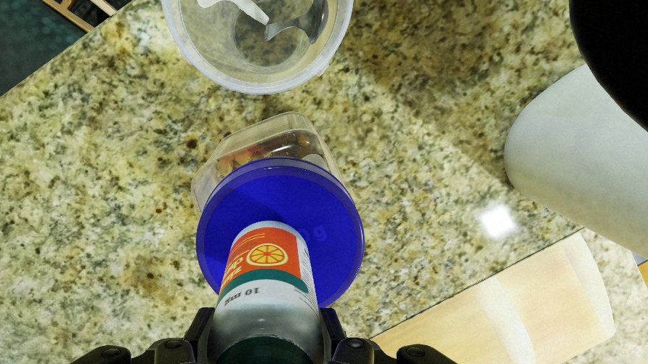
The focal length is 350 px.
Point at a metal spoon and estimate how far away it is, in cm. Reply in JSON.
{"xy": [316, 17], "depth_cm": 23.8}
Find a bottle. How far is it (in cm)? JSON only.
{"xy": [276, 272], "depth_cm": 15.8}
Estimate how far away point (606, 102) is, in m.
0.29
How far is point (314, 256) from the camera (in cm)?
23.1
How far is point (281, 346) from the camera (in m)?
0.12
